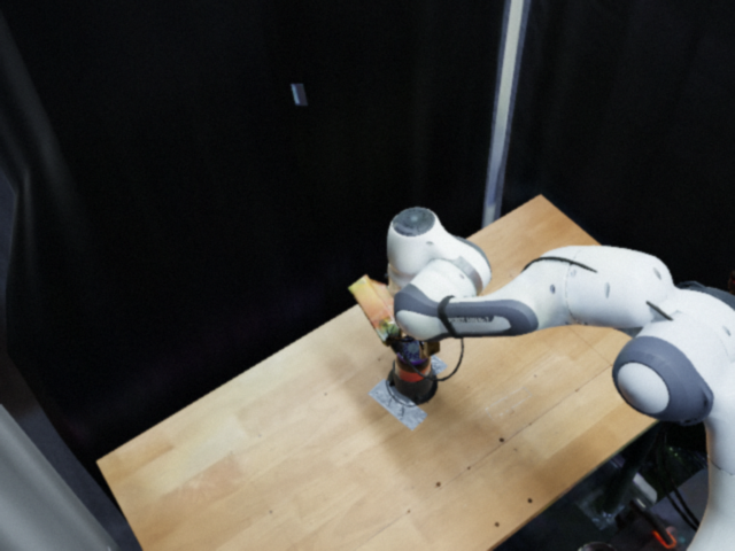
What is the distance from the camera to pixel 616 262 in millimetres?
1032

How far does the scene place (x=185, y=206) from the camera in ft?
5.381

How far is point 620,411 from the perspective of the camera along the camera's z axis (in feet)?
5.378

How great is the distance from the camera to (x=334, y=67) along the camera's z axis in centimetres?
167.7

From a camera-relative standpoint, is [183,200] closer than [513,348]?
Yes

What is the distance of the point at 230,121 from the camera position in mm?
1528

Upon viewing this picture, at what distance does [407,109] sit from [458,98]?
16.0 cm

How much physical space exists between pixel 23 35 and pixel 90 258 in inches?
19.42

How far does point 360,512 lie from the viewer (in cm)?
152.8

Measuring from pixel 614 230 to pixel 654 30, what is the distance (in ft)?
1.690

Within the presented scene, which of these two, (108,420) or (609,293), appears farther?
(108,420)

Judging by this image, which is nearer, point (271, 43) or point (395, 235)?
point (395, 235)

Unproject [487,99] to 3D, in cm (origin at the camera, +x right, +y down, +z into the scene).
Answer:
(30.0, -44.1, 202.3)

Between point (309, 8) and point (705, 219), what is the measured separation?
88.4 cm

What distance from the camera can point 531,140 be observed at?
6.600 ft

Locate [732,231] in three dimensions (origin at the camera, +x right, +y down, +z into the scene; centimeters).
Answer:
(71.5, -8.7, 158.6)

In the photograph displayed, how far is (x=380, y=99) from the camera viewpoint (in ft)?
5.967
